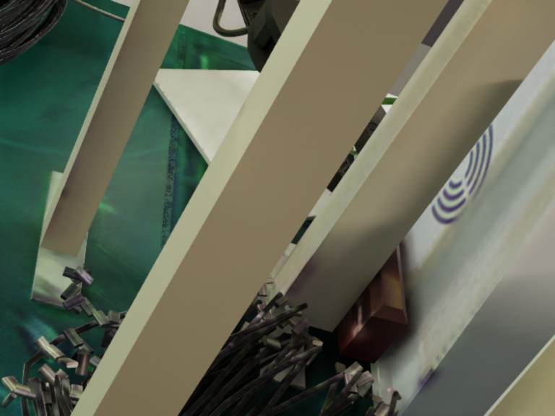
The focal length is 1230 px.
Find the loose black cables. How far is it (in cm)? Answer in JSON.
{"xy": [53, 396], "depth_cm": 76.2}
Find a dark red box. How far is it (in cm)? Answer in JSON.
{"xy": [368, 321], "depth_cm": 90.7}
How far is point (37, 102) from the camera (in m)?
1.012
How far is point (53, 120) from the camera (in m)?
1.004
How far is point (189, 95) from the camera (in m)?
1.093
